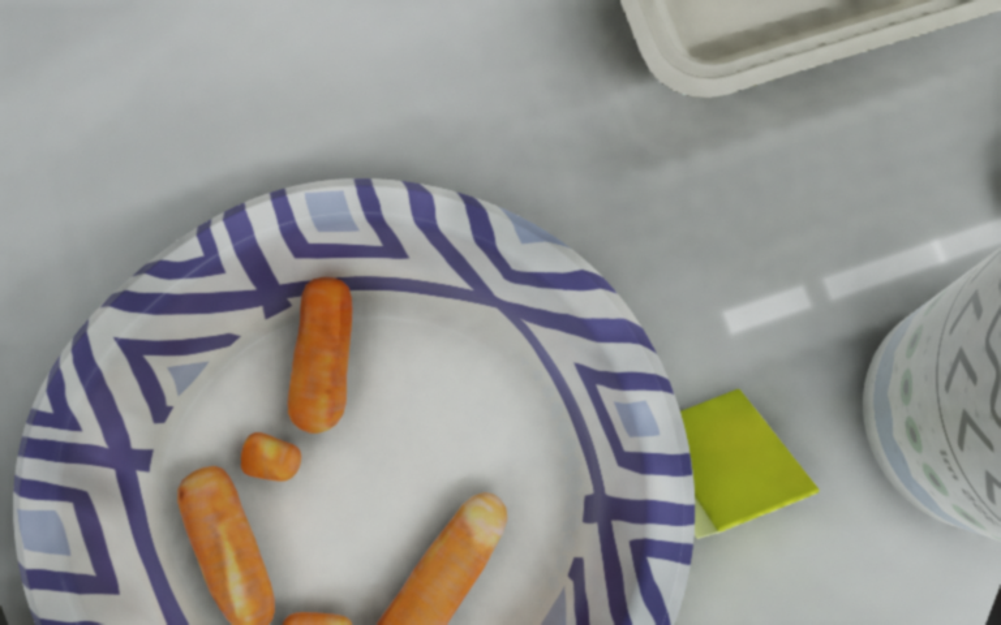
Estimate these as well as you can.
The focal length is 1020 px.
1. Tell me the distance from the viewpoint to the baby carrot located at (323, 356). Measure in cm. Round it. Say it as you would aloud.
Twenty-five centimetres
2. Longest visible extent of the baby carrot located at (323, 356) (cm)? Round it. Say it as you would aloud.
Four centimetres
